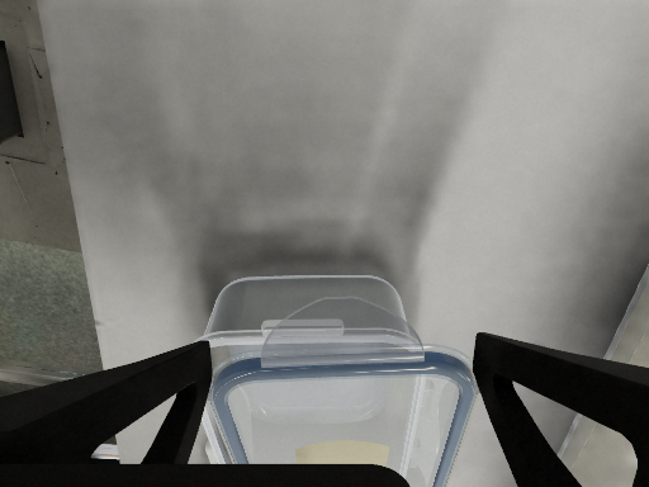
Question: Checking: how far is the spot at pixel x=43, y=70 from my camera right now? Tell me briefly.
Answer: The spot at pixel x=43, y=70 sits 47.1 cm from the camera.

Question: Checking: how far is the spot at pixel x=74, y=445 from my camera right now? Tell me briefly.
Answer: The spot at pixel x=74, y=445 sits 6.0 cm from the camera.

Question: Checking: how far is the spot at pixel x=555, y=463 from my camera right now? Tell me briefly.
Answer: The spot at pixel x=555, y=463 sits 9.3 cm from the camera.

Question: Checking: how far is the spot at pixel x=66, y=306 from my camera right now? Tell me briefly.
Answer: The spot at pixel x=66, y=306 sits 105.2 cm from the camera.

Question: Checking: how far is the spot at pixel x=14, y=349 from my camera right now? Tell me briefly.
Answer: The spot at pixel x=14, y=349 sits 115.4 cm from the camera.

Question: Checking: how far is the spot at pixel x=3, y=103 from my camera right now? Tell me briefly.
Answer: The spot at pixel x=3, y=103 sits 47.2 cm from the camera.

Question: Give me the range from the camera to the spot at pixel x=57, y=353. Tell me briefly.
Answer: Along the camera's viewing axis, the spot at pixel x=57, y=353 is 116.4 cm out.

